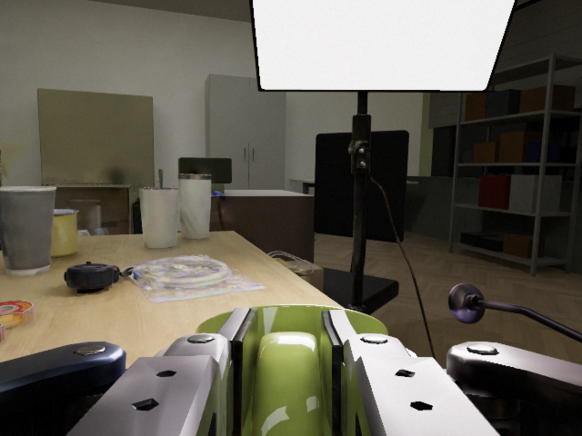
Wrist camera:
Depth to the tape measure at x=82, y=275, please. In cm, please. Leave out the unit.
54.6
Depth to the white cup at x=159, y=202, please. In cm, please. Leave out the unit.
85.3
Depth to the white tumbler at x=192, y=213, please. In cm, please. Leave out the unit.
98.4
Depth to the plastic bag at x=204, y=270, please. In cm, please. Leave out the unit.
62.6
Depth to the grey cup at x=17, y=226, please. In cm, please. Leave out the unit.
62.4
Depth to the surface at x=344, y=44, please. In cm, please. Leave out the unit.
58.0
